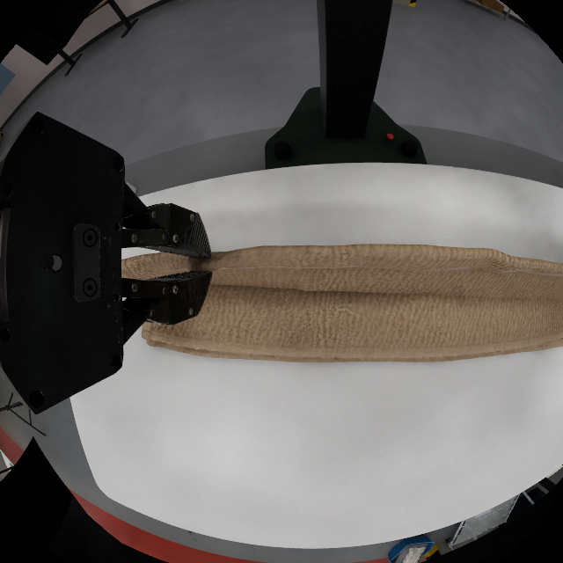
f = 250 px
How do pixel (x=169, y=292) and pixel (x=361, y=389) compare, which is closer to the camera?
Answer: pixel (x=169, y=292)
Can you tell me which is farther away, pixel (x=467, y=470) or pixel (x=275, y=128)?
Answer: pixel (x=275, y=128)
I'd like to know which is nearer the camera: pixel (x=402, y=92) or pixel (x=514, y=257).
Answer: pixel (x=514, y=257)
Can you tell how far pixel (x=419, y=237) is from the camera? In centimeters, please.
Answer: 26.5
